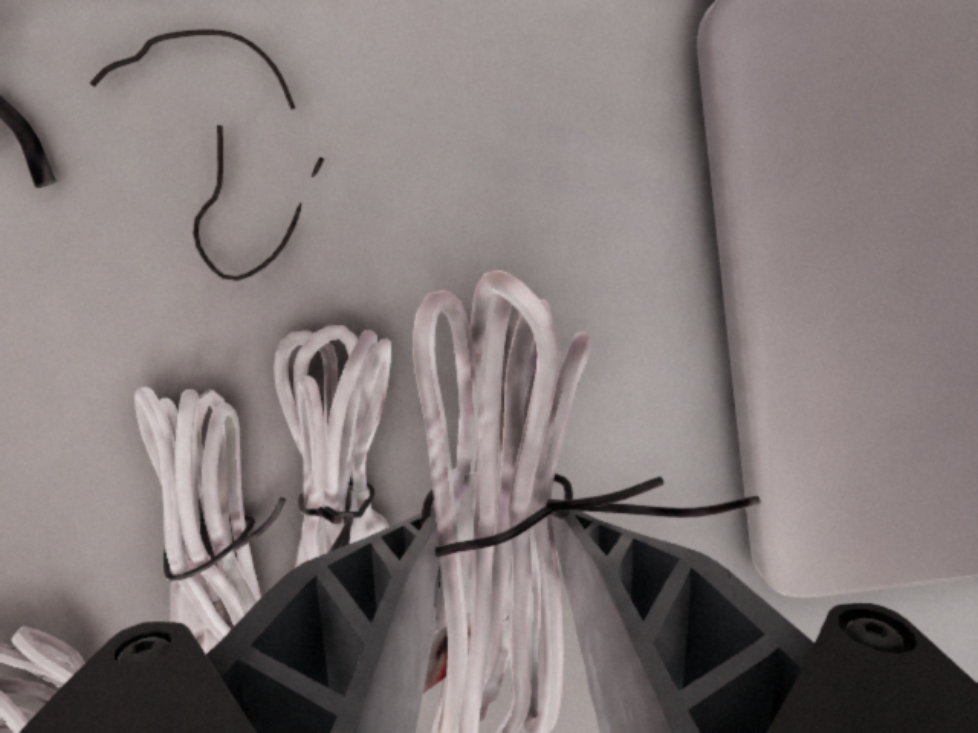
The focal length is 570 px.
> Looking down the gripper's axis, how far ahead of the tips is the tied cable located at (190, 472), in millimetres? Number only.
21
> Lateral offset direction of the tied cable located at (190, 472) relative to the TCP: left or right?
left
